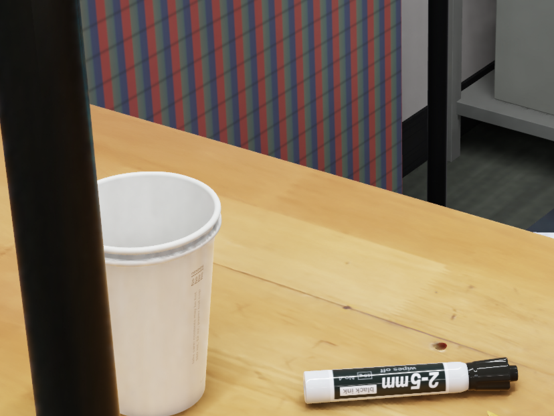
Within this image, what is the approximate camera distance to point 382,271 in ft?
3.845

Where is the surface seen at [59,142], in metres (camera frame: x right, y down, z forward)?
(-0.069, -0.021, 0.590)

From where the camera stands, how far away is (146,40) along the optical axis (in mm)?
2028

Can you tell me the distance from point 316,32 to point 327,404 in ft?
4.260

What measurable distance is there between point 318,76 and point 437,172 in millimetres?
357

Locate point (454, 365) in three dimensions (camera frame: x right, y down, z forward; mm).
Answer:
(100, 89, 1044)

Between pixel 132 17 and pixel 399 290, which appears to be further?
pixel 132 17

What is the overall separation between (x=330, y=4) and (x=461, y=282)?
1193mm

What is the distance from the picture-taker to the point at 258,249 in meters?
1.202

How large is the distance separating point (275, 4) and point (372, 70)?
0.857 feet

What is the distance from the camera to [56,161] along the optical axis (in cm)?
59.3

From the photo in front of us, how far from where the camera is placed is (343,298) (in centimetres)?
114.5

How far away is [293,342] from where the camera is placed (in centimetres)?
110.3

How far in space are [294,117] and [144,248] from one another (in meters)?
1.351

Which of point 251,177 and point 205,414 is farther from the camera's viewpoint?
point 251,177

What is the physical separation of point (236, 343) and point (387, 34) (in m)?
1.382

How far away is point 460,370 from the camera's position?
40.99 inches

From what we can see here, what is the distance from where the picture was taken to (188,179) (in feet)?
3.401

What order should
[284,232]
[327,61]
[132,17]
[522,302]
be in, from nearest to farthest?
[522,302] → [284,232] → [132,17] → [327,61]

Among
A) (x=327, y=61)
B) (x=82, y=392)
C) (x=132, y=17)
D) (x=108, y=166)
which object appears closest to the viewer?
(x=82, y=392)

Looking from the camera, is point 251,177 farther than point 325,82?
No

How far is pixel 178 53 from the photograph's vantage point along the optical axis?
2.082 m

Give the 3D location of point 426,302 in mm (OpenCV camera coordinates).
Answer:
(92, 58, 1138)
